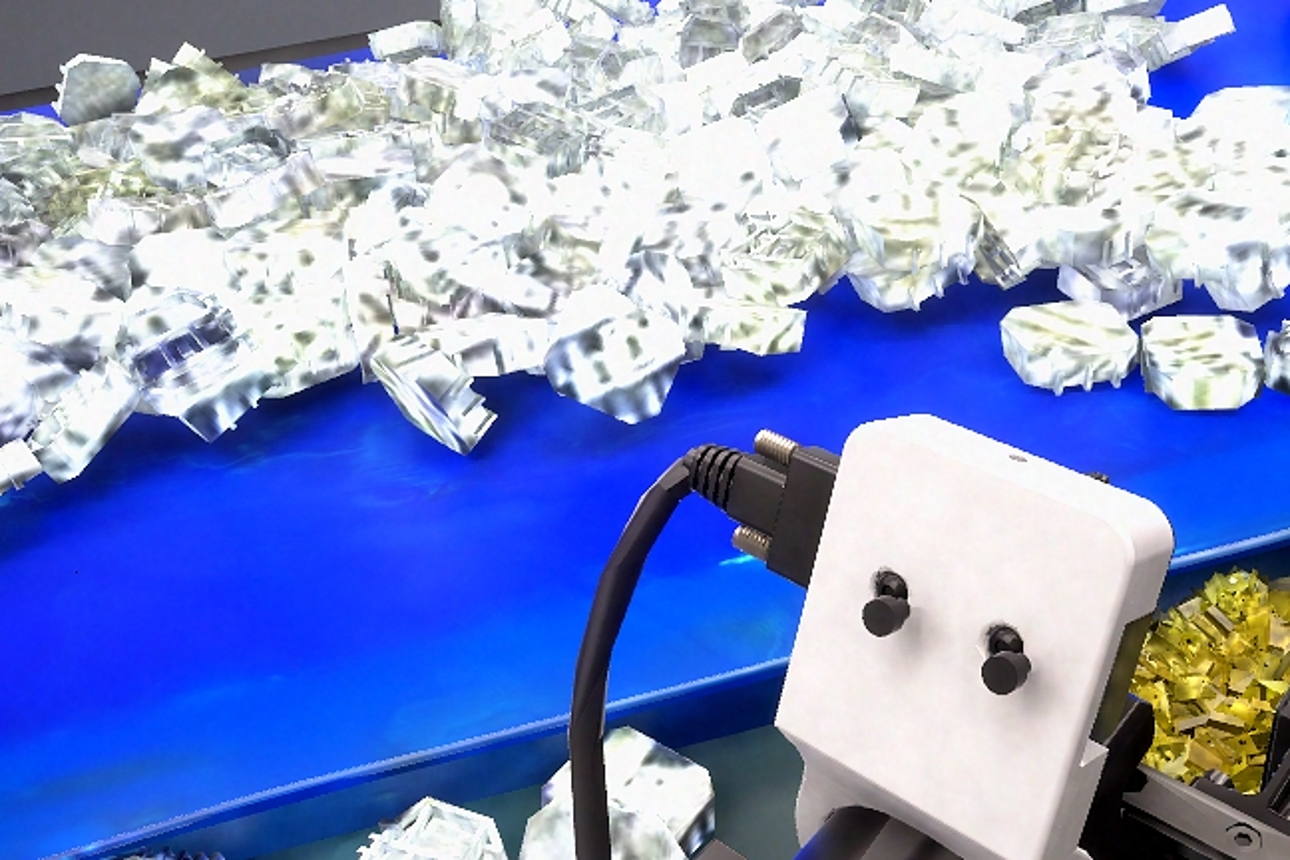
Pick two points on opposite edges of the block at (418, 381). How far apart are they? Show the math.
True span ≈ 5.1 cm
Endpoints: (378, 350), (483, 433)
Apparent span = √((483 - 378)² + (433 - 350)²) = 134 px
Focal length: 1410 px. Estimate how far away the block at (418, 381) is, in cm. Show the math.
Depth = focal length × true span / apparent span = 1410 × 5.1 / 134 = 53.7 cm
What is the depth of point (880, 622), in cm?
20.5
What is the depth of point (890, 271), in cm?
58.5
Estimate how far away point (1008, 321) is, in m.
0.569
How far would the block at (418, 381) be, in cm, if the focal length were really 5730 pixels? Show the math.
Depth = focal length × true span / apparent span = 5730 × 5.1 / 134 = 218.1 cm
